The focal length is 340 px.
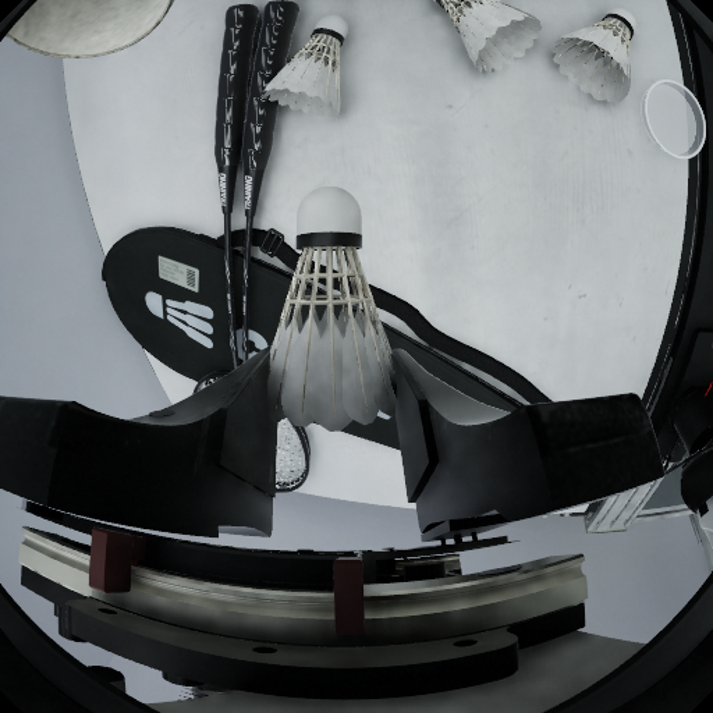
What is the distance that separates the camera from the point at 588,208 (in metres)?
0.216

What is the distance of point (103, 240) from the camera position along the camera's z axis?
375 millimetres

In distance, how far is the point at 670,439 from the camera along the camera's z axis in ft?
0.927

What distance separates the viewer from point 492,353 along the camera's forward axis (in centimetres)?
31.9

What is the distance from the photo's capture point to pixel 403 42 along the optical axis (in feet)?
0.598

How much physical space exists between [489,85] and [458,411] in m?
0.261

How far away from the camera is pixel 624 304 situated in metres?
0.247

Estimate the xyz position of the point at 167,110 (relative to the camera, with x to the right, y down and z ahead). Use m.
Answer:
(-0.202, -0.264, 0.253)

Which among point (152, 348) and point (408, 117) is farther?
point (152, 348)

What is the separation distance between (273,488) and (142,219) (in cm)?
39.1

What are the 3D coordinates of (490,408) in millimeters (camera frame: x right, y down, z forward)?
(33, 13, 77)

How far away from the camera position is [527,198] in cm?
23.0

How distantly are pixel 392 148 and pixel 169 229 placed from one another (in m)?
0.259

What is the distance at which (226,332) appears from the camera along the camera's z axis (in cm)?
38.8

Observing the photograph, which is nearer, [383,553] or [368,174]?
[383,553]

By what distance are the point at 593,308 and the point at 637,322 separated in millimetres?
55

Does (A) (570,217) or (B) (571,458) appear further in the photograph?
(A) (570,217)
